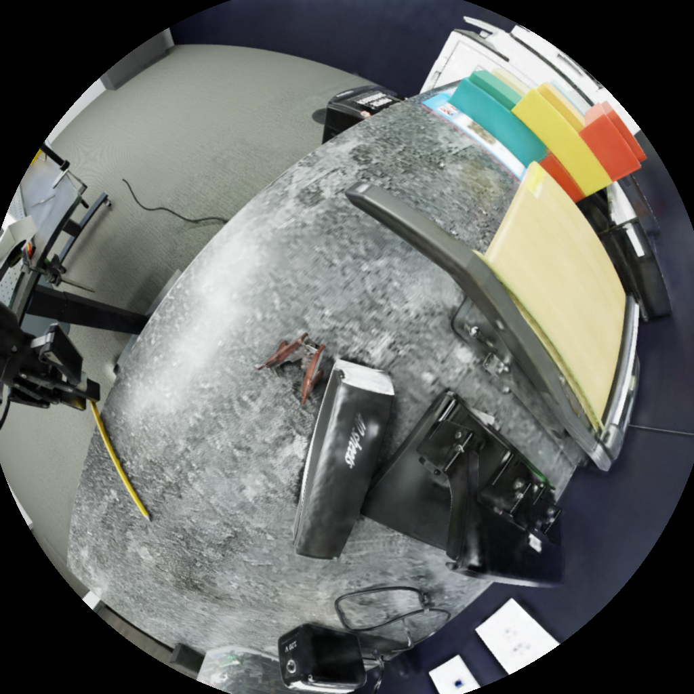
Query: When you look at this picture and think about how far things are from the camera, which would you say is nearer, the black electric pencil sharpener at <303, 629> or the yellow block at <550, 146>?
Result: The black electric pencil sharpener.
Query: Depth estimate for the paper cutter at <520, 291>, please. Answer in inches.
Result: Roughly 7.9 inches.
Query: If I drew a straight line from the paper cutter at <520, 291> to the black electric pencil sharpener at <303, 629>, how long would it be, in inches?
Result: Roughly 19.3 inches.
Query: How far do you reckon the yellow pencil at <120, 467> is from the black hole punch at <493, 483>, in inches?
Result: Roughly 16.3 inches.
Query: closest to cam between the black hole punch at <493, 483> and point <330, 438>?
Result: Point <330, 438>.
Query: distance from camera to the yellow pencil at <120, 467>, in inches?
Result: Roughly 6.9 inches.
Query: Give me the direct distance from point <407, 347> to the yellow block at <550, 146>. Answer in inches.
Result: Roughly 16.6 inches.
